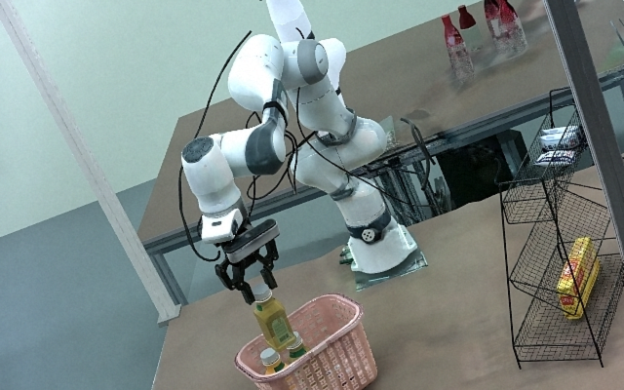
breadth of the yellow bottle at pixel x=273, y=309:
0.2 feet
